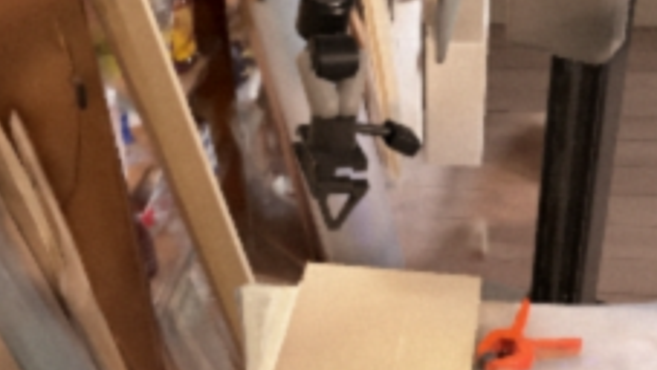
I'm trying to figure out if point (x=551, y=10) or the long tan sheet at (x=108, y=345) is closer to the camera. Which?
Point (x=551, y=10)
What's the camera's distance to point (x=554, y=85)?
6.1 ft
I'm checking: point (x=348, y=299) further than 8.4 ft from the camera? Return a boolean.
False
